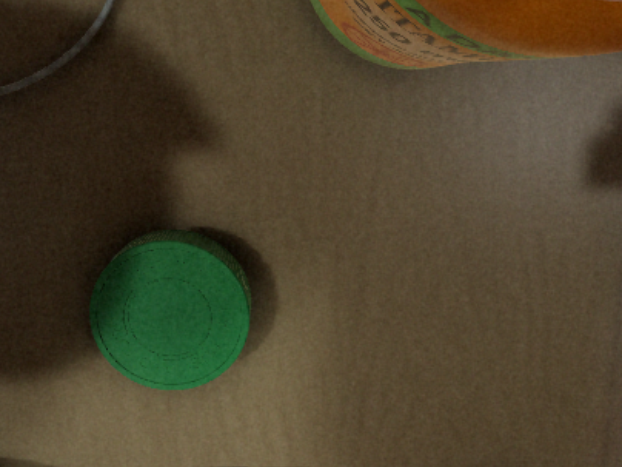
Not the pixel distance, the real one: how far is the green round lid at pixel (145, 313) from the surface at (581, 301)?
Approximately 19.9 centimeters.

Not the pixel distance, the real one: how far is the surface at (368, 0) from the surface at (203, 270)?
Approximately 13.9 centimeters.

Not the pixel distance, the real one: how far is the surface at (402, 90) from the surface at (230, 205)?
Approximately 9.0 centimeters.

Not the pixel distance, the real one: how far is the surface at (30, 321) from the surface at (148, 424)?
Approximately 7.6 centimeters.

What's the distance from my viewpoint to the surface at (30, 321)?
Approximately 27.0 centimeters.

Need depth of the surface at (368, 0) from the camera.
Approximately 14.9 centimeters.

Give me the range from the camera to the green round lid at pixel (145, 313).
Approximately 25.3 centimeters.

